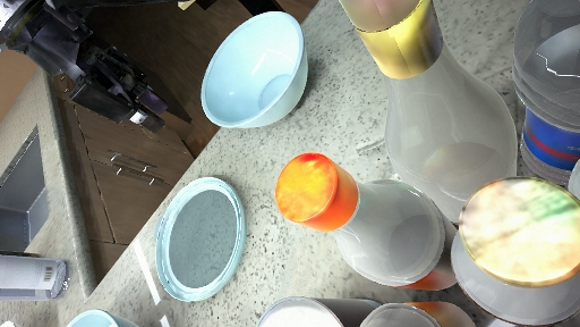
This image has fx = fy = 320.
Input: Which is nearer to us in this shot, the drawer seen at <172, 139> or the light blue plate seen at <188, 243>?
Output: The light blue plate
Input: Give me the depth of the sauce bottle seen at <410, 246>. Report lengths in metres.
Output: Approximately 0.176m
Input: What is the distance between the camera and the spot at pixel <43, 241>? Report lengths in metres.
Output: Approximately 0.813m
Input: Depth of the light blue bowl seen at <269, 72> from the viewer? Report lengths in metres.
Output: Approximately 0.529m
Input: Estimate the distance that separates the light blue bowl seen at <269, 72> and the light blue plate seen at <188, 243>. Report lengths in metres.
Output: Approximately 0.309m
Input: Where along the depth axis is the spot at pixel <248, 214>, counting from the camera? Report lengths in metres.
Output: Approximately 0.466m
